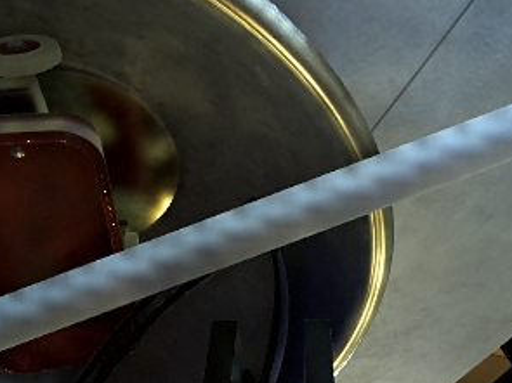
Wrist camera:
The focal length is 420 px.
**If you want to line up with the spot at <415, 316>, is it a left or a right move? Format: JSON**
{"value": "right"}

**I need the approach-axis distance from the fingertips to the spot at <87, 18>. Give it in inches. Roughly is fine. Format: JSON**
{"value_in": 2}

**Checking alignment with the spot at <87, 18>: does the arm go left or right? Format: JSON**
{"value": "left"}

